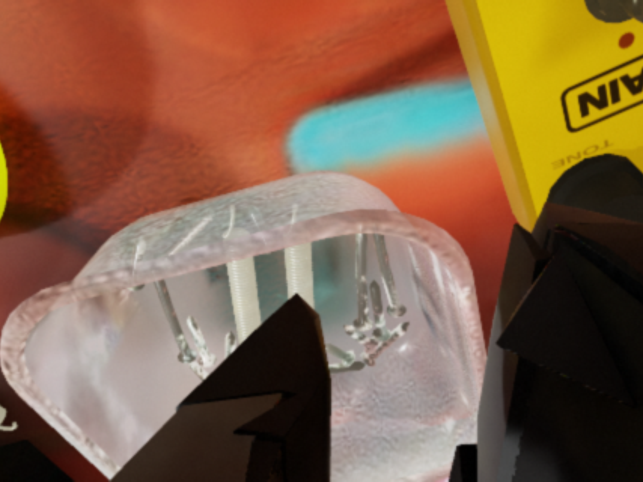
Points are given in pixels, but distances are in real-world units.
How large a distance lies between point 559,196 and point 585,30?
0.130 feet

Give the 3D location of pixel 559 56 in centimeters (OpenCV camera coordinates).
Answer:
(5.1, -3.9, 11.9)

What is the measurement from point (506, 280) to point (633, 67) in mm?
84

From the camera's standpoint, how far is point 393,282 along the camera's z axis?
185 mm

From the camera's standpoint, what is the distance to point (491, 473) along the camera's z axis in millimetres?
69

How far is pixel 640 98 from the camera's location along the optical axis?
4.98 inches

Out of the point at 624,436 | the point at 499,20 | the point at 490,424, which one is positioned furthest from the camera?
the point at 499,20

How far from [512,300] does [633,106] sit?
0.091 metres

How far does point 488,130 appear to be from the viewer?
151 millimetres

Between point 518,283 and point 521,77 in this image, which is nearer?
point 518,283

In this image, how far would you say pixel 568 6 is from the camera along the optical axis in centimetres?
11.2

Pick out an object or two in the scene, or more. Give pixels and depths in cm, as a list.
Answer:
- small grey screw (390, 288): 18.5 cm

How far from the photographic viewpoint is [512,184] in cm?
15.0

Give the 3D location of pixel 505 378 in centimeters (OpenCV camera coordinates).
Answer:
(2.1, 1.6, 6.4)

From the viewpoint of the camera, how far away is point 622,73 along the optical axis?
0.122 metres

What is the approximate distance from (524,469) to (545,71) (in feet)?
0.296

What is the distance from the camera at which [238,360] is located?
6.1 centimetres

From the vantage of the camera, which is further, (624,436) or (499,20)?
(499,20)
